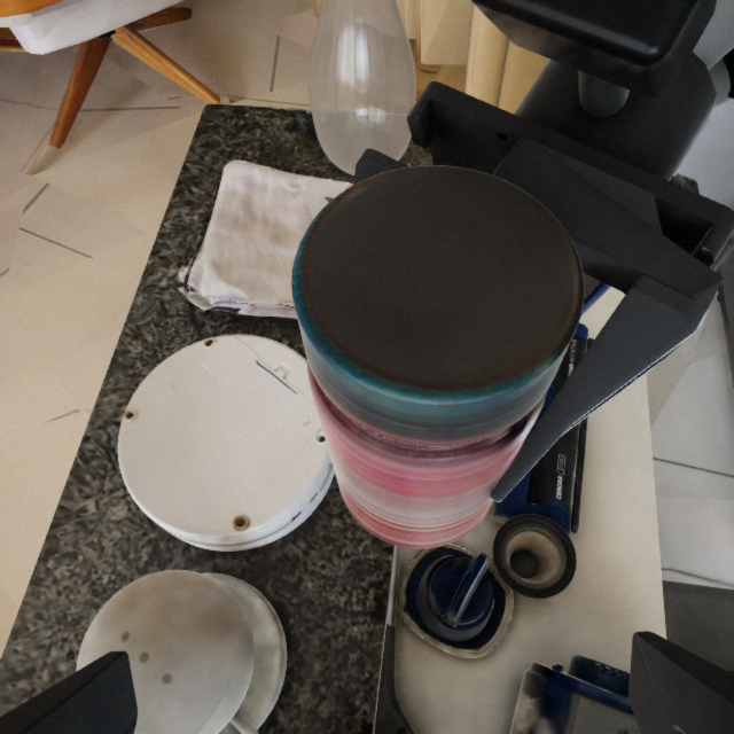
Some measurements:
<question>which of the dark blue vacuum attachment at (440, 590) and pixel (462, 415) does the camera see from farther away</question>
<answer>The dark blue vacuum attachment at (440, 590)</answer>
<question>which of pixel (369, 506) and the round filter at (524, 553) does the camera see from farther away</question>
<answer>The round filter at (524, 553)</answer>
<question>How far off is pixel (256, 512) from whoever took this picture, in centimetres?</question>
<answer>40.8 centimetres</answer>
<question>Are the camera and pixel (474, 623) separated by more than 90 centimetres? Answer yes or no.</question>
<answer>No</answer>
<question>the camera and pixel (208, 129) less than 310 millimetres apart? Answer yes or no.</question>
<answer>No</answer>
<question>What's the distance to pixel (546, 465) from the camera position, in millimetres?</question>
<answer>577 millimetres</answer>
